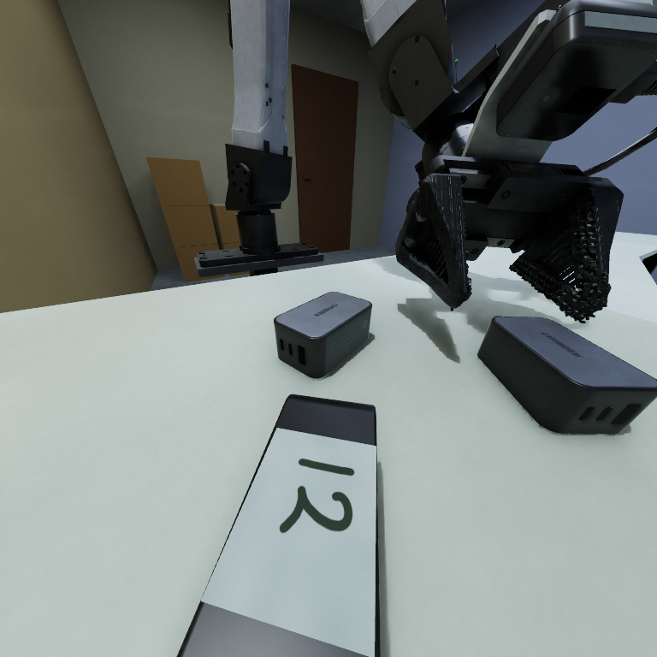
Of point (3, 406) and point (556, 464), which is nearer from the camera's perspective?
point (556, 464)

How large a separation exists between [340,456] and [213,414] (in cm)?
8.7

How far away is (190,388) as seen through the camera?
13.3 cm

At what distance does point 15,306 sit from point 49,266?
298mm

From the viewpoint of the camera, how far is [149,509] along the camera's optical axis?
0.271 feet

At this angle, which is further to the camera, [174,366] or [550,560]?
[174,366]

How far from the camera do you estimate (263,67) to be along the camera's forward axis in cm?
25.8

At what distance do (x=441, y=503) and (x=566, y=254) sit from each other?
18.1cm

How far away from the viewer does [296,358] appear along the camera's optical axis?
0.464 feet

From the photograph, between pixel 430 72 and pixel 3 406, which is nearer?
pixel 3 406

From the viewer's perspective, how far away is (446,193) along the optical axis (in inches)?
5.38

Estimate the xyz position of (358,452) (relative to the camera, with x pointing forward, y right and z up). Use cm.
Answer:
(5.9, 0.8, -3.2)

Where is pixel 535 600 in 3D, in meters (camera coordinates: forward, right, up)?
(0.065, 0.059, -0.077)

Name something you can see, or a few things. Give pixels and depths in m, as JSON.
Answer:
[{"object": "black charger", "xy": [543, 353], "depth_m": 0.115}]

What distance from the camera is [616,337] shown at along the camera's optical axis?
0.19 meters

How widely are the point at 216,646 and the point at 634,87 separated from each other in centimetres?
24.1

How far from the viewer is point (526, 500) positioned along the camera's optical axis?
0.283 feet

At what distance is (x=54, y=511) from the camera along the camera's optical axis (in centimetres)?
8.2
